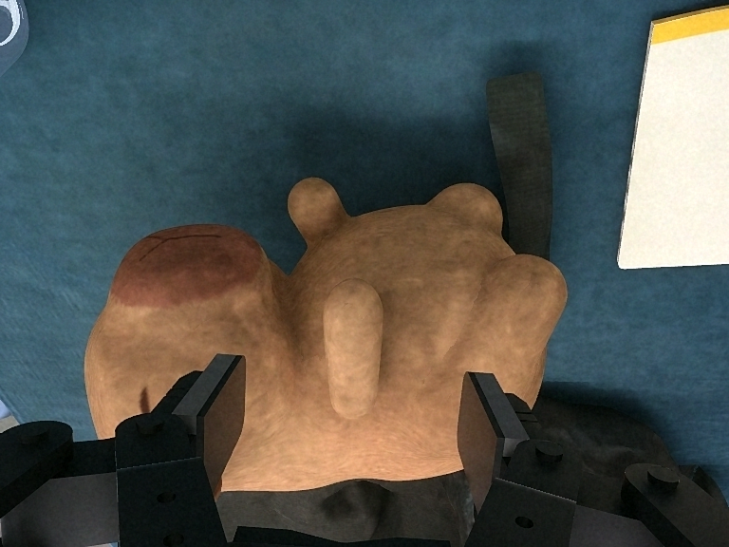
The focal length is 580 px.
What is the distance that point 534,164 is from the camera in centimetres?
27.3

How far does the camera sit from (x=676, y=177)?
0.970 feet

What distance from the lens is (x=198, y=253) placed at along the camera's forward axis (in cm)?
22.8

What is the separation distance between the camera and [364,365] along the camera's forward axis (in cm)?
20.8

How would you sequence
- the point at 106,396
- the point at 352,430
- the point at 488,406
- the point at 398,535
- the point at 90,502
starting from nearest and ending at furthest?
the point at 90,502 → the point at 488,406 → the point at 106,396 → the point at 352,430 → the point at 398,535

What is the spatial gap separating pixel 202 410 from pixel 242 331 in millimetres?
108

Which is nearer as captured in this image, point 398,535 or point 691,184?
point 691,184

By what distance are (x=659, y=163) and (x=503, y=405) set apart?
21.8 centimetres

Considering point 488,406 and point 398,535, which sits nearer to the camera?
point 488,406

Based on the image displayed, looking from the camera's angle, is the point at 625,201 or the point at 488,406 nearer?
the point at 488,406

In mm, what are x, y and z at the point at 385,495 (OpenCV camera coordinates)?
(18, 184, 480)

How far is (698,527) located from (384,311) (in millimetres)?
148

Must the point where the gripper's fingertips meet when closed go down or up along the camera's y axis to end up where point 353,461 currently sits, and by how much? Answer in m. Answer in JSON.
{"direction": "down", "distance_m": 0.048}

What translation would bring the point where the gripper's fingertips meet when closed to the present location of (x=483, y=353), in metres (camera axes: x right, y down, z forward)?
(0.049, -0.002, 0.072)

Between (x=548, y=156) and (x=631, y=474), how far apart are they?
0.640ft

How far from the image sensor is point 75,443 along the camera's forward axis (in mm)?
108

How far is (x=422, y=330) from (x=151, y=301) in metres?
0.105

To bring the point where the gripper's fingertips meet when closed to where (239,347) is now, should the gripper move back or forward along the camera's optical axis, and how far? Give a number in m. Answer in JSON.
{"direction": "forward", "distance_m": 0.070}

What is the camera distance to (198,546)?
2.74 inches

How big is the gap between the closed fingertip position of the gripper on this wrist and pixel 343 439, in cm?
10.0

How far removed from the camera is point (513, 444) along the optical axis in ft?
0.375

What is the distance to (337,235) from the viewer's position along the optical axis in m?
0.262

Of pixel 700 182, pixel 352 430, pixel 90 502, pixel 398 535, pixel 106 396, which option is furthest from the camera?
pixel 398 535

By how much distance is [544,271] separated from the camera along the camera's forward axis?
22.6 cm

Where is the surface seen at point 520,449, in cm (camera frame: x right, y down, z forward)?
(2.9, 3.3, 10.8)

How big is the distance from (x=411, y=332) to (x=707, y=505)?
0.138m

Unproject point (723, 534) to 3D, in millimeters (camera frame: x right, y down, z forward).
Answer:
(54, 39, 88)
